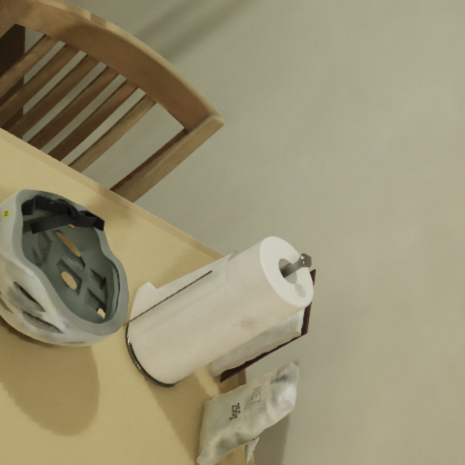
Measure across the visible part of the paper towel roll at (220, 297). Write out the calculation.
Real span: about 29.9 cm
Opposite edges: (132, 349), (298, 253)
Apparent span = sqrt((298 - 132)^2 + (349 - 253)^2) = 192 px
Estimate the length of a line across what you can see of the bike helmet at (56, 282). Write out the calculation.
Real span: about 23.8 cm
Opposite edges: (19, 191), (83, 345)
Apparent span = sqrt((83 - 19)^2 + (345 - 191)^2) = 167 px
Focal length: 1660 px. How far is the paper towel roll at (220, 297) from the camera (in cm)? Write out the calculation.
Distance from the camera = focal length * real span / apparent span = 1660 * 29.9 / 192 = 258.5 cm
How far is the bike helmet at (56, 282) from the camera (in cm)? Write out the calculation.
Distance from the camera = focal length * real span / apparent span = 1660 * 23.8 / 167 = 236.6 cm
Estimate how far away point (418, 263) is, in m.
2.706
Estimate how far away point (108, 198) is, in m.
2.714
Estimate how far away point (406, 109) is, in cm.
289.1
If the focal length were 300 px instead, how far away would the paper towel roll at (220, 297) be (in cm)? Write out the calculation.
Distance from the camera = focal length * real span / apparent span = 300 * 29.9 / 192 = 46.7 cm
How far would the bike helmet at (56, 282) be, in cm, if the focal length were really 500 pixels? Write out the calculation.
Distance from the camera = focal length * real span / apparent span = 500 * 23.8 / 167 = 71.3 cm
